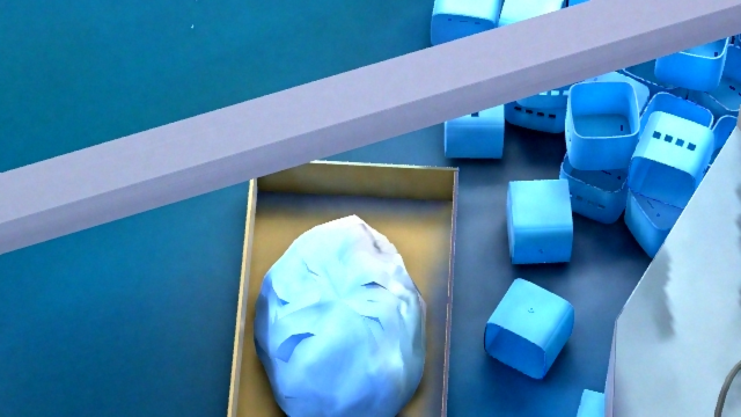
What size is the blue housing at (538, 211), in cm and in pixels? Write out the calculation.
Real span ≈ 9.2 cm
Endpoints: (537, 180), (541, 262)
Span in pixels = √((541 - 537)² + (262 - 180)²) = 82 px
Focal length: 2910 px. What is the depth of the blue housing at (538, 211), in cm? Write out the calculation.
Depth = focal length · real span / span in pixels = 2910 · 9.2 / 82 = 326.5 cm
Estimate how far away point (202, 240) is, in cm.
326.1
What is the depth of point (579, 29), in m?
2.042
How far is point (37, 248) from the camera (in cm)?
325.4
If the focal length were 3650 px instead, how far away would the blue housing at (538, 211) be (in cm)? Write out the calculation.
Depth = focal length · real span / span in pixels = 3650 · 9.2 / 82 = 409.5 cm
